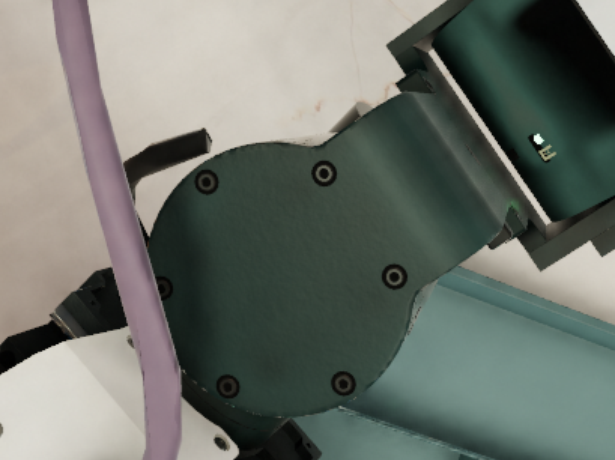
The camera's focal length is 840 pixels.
The distance from the camera to the spot at 164,60 is 40.5 centimeters.
Of the pair the spot at 211,223 and the spot at 128,105, the one farther out is the spot at 128,105.
The spot at 239,87 is at a depth of 40.8 centimeters.
